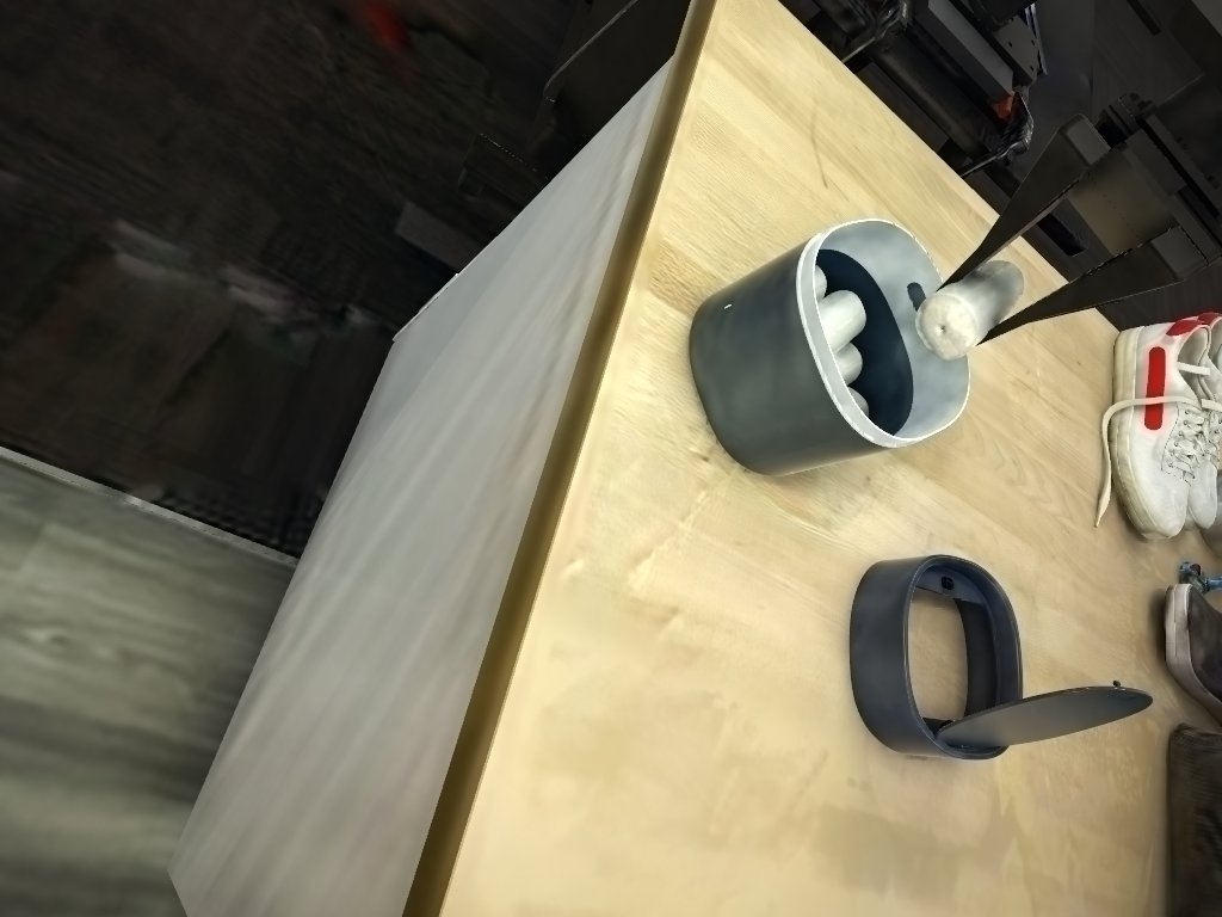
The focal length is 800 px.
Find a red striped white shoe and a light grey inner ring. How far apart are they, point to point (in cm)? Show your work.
Red striped white shoe: pixel (1155, 432), depth ~ 78.7 cm
Light grey inner ring: pixel (889, 269), depth ~ 50.9 cm
Gap across the image ~ 37.3 cm
Depth gap = 78.7 - 50.9 = 27.8 cm
Total distance = sqrt(gap across the image**2 + depth gap**2) = sqrt(37.3**2 + 27.8**2) = 46.5 cm
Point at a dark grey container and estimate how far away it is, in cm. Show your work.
Location: (742, 359)
Opposite edges: (739, 278), (816, 467)
Apparent span = sqrt((816 - 739)**2 + (467 - 278)**2) = 204 px
True span ~ 12.3 cm
Depth = focal length * true span / apparent span = 800 * 12.3 / 204 = 48.2 cm
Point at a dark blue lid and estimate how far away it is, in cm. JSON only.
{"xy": [980, 609], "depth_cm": 59.2}
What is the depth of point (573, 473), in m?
0.438
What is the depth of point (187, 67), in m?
1.227
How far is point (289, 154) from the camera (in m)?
1.289
